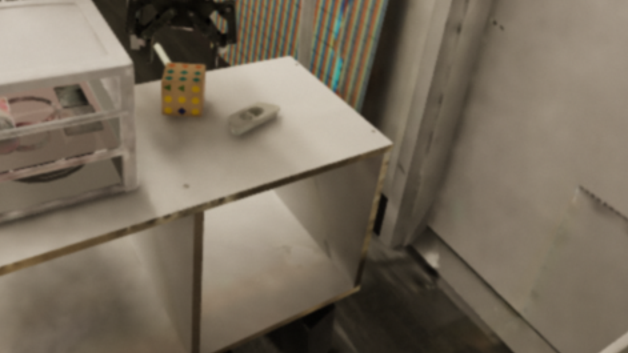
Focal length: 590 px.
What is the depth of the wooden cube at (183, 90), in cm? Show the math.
True span ≈ 7.7 cm
Opposite edges: (183, 63), (183, 115)
Span in the image = 115 − 63 = 52 px
Distance from the camera = focal length × true span / span in the image = 590 × 7.7 / 52 = 87.4 cm
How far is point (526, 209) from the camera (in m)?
1.525
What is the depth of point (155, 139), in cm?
80.4
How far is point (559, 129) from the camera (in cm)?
139.0
